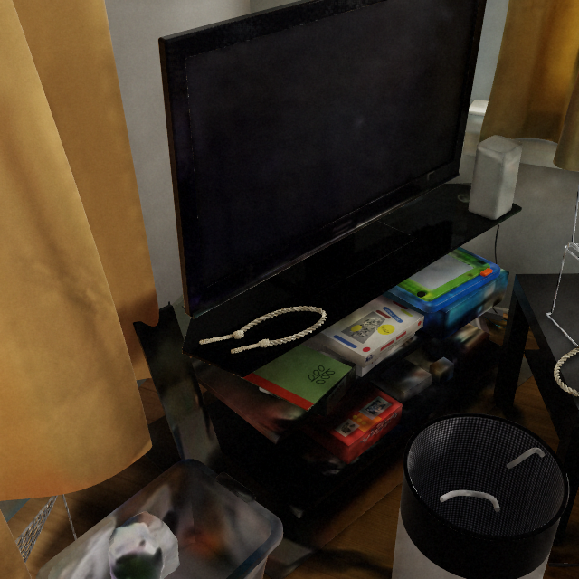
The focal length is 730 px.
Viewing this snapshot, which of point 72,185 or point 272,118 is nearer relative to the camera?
point 72,185

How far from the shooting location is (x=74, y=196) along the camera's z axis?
128.3cm

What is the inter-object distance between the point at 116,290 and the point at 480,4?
1.17 metres

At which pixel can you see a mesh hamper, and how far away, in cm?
(483, 488), 168.1 cm

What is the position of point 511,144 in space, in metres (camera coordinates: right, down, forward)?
(0.621, -0.406, 2.047)

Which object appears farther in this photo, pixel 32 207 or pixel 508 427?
pixel 508 427

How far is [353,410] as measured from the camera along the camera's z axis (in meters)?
2.02

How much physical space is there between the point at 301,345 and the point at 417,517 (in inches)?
25.40

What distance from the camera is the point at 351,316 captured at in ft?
6.61

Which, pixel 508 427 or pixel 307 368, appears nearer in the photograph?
pixel 508 427

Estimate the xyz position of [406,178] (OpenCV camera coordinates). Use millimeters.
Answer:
(323, -305, 2017)

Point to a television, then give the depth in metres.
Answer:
(331, 143), 1.720 metres

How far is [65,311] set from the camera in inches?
52.64

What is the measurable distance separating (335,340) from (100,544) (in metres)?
0.75

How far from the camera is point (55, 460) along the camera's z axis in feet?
4.87

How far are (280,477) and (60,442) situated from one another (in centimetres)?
65.4

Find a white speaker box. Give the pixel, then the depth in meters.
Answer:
(488, 165), 2.049 meters

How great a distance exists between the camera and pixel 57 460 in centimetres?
148.6

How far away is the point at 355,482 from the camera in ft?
6.60

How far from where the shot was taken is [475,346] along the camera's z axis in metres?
2.25
